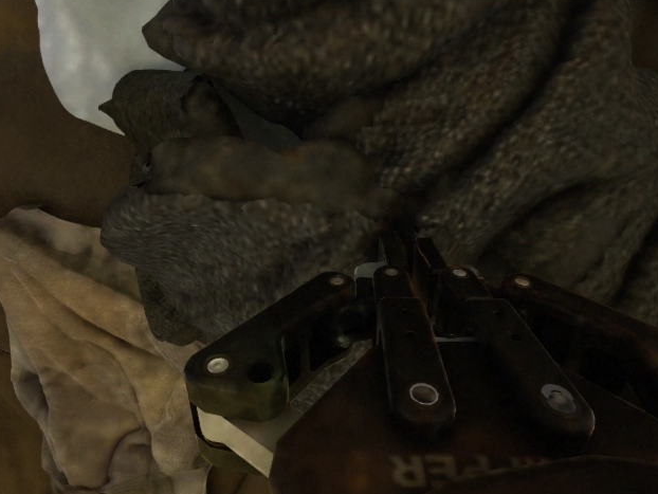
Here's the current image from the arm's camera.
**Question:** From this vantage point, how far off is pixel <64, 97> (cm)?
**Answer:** 36.4 centimetres.

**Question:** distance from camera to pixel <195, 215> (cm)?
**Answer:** 16.1 centimetres.

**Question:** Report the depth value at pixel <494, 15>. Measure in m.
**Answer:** 0.143 metres.

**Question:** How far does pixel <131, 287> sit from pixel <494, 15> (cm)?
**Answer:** 51.7 centimetres.

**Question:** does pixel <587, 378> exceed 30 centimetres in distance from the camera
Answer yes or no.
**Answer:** No.

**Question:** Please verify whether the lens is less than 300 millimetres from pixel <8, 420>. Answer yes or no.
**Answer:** No.

